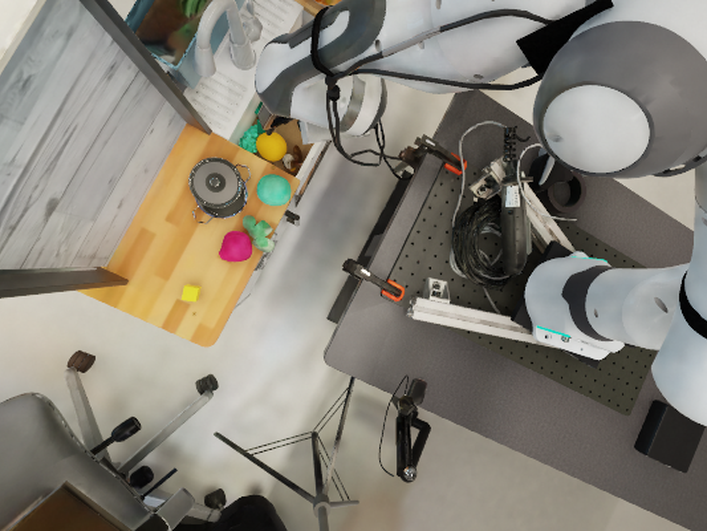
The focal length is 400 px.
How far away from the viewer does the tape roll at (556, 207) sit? 753 mm
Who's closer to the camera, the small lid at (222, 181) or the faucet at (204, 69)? The faucet
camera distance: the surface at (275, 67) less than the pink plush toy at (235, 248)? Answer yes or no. Yes
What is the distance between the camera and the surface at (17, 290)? 517 mm
